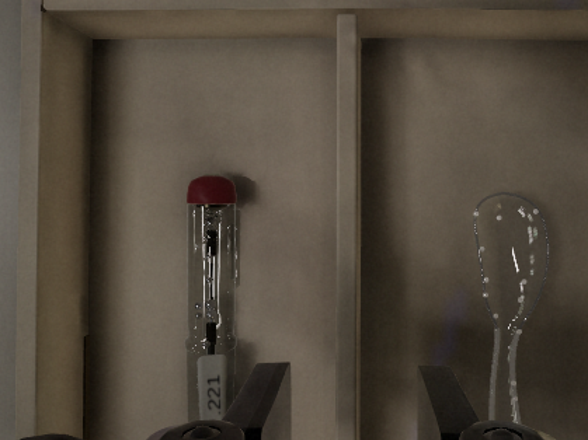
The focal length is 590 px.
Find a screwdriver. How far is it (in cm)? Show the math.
Pixel: (211, 261)
Edge pixels: (186, 297), (235, 298)
Size in the image = √((235 − 186)² + (298 − 297)²) = 49 px
True size ≈ 1.4 cm
Distance = focal length × true size ÷ size in the image = 590 × 1.4 ÷ 49 = 16.9 cm
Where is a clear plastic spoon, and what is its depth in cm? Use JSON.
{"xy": [511, 273], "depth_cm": 18.5}
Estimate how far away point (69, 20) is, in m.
0.170
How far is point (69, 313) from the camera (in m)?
0.176
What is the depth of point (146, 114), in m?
0.187
